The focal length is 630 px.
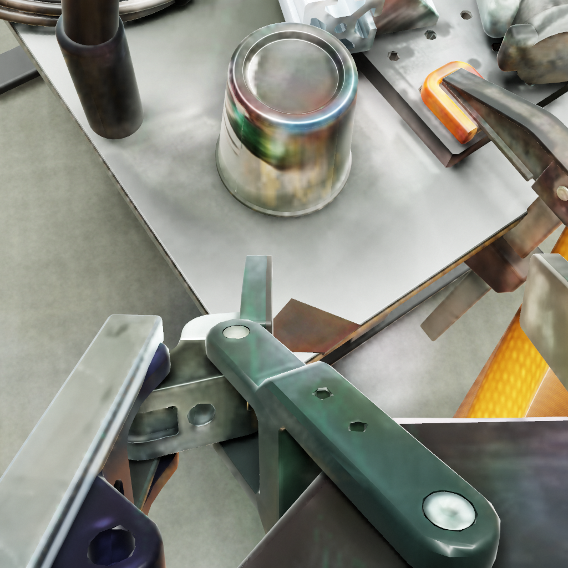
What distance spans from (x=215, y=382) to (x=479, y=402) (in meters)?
0.312

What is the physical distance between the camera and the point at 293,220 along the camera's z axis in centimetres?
30.2

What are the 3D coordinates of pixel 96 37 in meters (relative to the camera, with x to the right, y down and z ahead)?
(-0.075, -0.099, 0.251)

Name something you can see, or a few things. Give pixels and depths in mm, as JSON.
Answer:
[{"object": "metal cup", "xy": [307, 130], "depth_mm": 246}]

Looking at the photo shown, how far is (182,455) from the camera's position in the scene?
1007 millimetres

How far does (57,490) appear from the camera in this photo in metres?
0.076

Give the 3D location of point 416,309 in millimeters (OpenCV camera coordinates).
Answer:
(239, 45, 1123)

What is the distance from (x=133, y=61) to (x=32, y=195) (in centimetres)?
90.0

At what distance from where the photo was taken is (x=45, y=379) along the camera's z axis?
1031 millimetres

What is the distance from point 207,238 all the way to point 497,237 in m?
0.146

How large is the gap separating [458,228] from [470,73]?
0.248 ft

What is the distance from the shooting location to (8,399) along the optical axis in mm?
1016

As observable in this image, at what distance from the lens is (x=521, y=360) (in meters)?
0.374

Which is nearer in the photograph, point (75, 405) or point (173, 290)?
point (75, 405)

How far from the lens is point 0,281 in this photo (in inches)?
42.60

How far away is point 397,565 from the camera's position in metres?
0.073

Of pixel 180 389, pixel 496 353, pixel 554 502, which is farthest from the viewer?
pixel 496 353

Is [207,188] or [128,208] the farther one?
[128,208]
